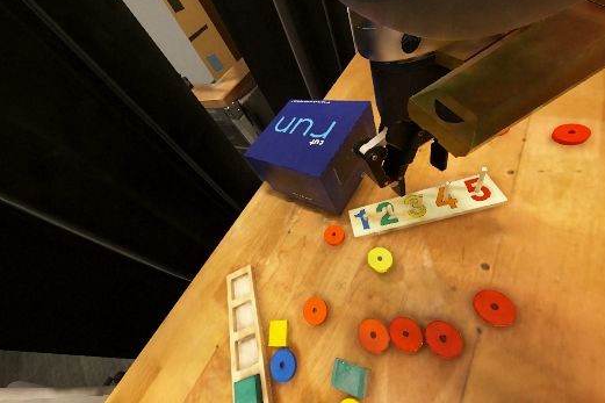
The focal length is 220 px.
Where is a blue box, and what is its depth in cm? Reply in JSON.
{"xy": [325, 151], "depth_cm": 35.0}
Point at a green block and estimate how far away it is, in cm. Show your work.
Position in the image: (348, 379)
Opposite edges: (333, 371), (370, 386)
Size in pixels = sqrt((370 - 333)^2 + (386 - 371)^2) = 40 px
True size ≈ 4.8 cm
Distance = focal length * true size / size in pixels = 220 * 4.8 / 40 = 26.4 cm
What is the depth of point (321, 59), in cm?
80.0
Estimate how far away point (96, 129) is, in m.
0.394
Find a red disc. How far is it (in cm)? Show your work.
Position in the image: (506, 309)
Opposite edges: (483, 319), (506, 296)
Size in pixels = sqrt((506 - 483)^2 + (319 - 296)^2) = 33 px
True size ≈ 3.8 cm
Distance = focal length * true size / size in pixels = 220 * 3.8 / 33 = 25.3 cm
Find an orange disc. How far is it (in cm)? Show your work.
Position in the image: (381, 331)
Opposite edges: (359, 335), (389, 335)
Size in pixels = 389 - 359 = 30 px
True size ≈ 3.7 cm
Distance = focal length * true size / size in pixels = 220 * 3.7 / 30 = 27.1 cm
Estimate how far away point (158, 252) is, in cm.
46.9
